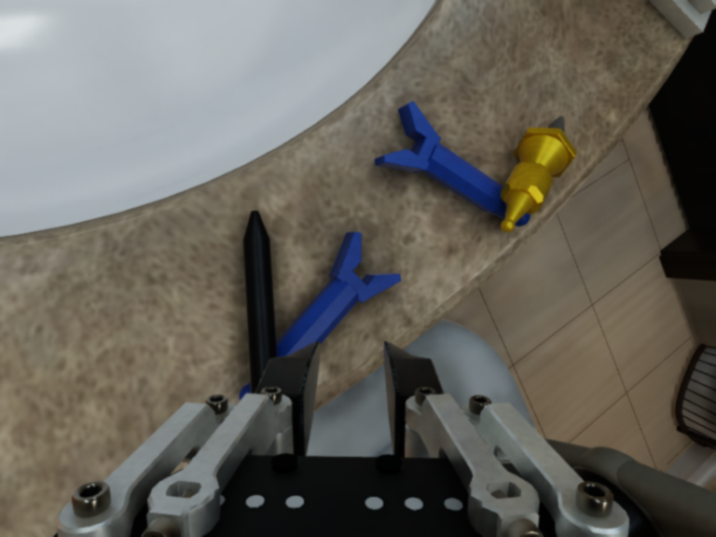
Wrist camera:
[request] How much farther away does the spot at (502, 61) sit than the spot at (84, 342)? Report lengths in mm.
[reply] 76 mm
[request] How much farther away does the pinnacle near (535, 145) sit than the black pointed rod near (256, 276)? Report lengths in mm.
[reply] 49 mm
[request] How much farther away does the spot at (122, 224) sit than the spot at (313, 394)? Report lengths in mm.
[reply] 58 mm
